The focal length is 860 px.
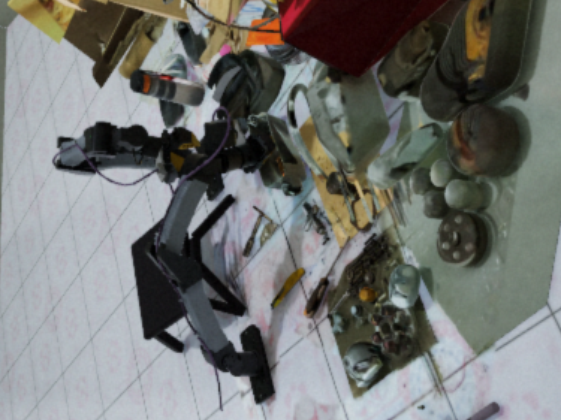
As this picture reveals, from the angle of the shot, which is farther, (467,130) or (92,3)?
(92,3)

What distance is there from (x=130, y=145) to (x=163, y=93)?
18.80 inches

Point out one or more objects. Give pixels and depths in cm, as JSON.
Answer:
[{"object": "grey engine casing", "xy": [334, 112], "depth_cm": 183.2}, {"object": "dark olive mat", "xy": [383, 281], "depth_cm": 188.1}]

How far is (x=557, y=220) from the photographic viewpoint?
5.015 feet

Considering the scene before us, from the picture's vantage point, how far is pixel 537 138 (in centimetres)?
157.9

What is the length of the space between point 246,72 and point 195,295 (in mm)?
599

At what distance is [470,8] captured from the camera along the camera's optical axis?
1652 millimetres

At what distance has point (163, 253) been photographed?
198.3 cm

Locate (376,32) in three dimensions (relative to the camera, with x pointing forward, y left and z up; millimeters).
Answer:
(1765, -196, 364)

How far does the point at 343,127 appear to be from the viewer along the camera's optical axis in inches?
71.27

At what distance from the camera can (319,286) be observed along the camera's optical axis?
2.024 metres

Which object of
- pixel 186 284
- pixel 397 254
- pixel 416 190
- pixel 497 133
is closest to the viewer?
pixel 497 133

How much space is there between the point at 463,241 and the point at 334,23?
502 millimetres

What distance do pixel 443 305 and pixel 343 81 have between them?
52.4 centimetres

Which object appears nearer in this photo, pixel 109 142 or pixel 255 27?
pixel 255 27

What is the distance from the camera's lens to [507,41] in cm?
158.3

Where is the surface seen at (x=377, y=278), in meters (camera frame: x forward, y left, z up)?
(1.898, -0.213, -0.151)

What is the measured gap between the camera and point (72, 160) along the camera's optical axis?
2.308 metres
